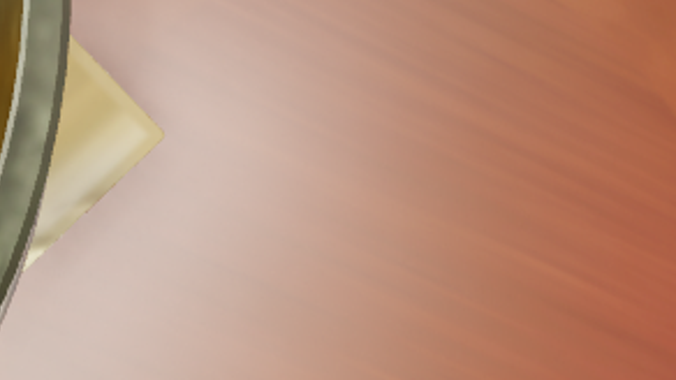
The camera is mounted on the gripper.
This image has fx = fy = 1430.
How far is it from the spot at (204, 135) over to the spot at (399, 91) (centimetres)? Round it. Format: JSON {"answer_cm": 6}
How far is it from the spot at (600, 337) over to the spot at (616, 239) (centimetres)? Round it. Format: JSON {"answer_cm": 3}
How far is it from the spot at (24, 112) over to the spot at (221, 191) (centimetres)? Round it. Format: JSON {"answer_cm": 17}
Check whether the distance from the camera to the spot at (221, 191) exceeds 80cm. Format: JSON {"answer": false}
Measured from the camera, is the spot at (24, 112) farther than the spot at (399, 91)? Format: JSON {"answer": false}
